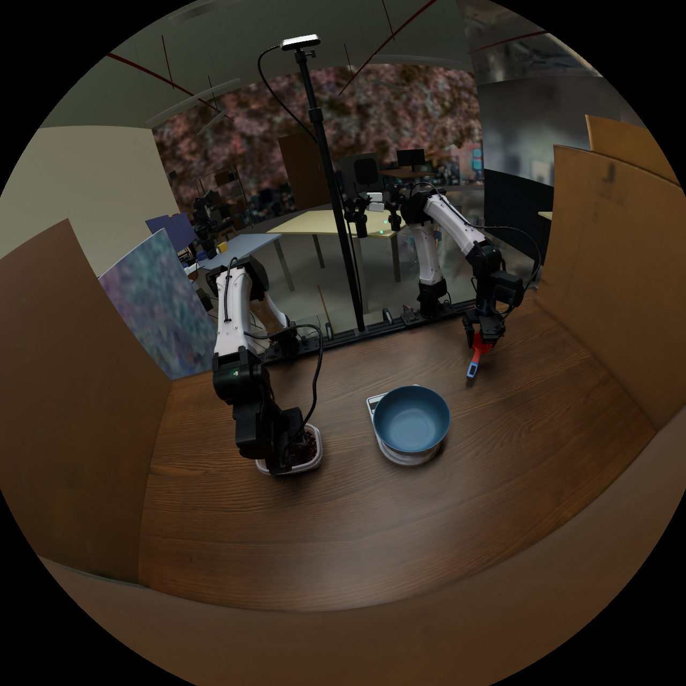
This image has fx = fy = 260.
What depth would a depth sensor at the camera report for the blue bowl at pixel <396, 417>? 23.3in
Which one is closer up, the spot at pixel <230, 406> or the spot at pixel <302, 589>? the spot at pixel <302, 589>
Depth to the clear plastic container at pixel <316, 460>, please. 20.4in
